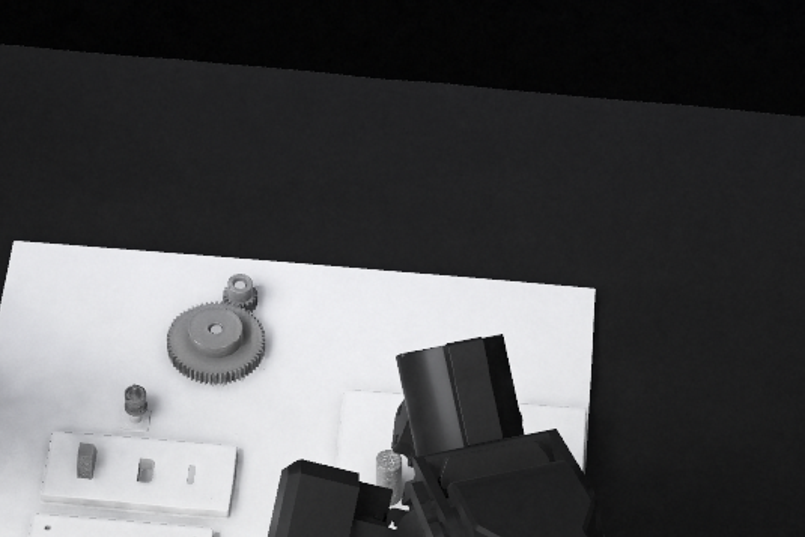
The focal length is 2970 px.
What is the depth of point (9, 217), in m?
1.98
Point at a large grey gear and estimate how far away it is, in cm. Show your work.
Pixel: (238, 325)
Opposite edges: (167, 342), (264, 342)
Apparent span = 264 − 167 = 97 px
True span ≈ 6.2 cm
Distance from the camera = focal length × true span / apparent span = 2970 × 6.2 / 97 = 189.8 cm
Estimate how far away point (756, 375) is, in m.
1.91
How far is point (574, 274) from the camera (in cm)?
195.9
